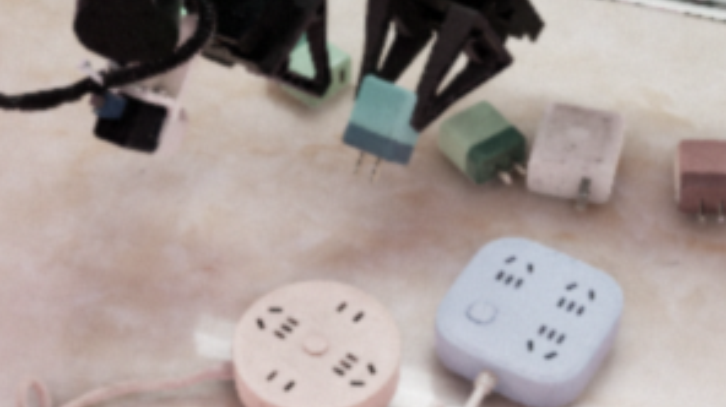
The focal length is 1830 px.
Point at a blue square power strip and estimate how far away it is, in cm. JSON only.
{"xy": [548, 312], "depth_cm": 110.1}
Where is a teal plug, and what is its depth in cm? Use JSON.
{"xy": [369, 118], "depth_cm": 113.5}
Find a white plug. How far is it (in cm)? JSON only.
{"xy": [589, 136], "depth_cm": 119.4}
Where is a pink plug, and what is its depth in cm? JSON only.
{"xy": [714, 167], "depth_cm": 118.0}
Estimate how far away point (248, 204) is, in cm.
120.5
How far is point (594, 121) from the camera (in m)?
1.203
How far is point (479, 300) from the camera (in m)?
1.108
